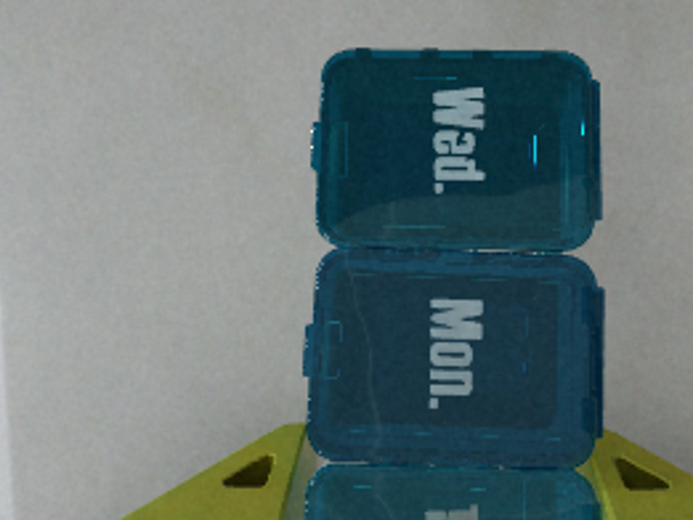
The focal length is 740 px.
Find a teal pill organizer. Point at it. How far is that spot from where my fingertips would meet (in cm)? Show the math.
Where the fingertips would meet: at (442, 427), depth ≈ 12.0 cm
Teal pill organizer: at (460, 502), depth ≈ 9.8 cm
Ahead = object depth - fingertip depth = 9.8 - 12.0 = -2.2 cm
Right of the fingertips ≈ 0.2 cm
Down from the fingertips ≈ 0.3 cm
Distance = sqrt(ahead^2 + right^2 + down^2) = sqrt((-2.2)^2 + 0.2^2 + 0.3^2) = 2.2 cm
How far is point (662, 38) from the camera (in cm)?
16.8
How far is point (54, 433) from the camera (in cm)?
14.9
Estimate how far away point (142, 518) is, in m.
0.093
